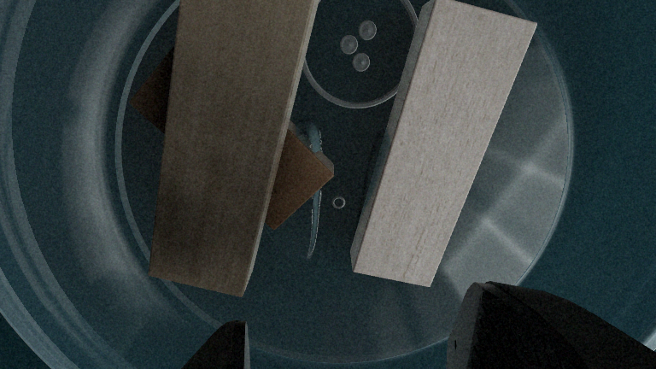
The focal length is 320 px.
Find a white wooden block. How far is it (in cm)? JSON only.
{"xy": [470, 76], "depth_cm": 9.2}
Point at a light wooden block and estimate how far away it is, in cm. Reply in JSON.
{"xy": [193, 236], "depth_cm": 9.3}
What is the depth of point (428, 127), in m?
0.097
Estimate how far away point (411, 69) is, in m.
0.094
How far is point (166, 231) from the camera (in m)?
0.092
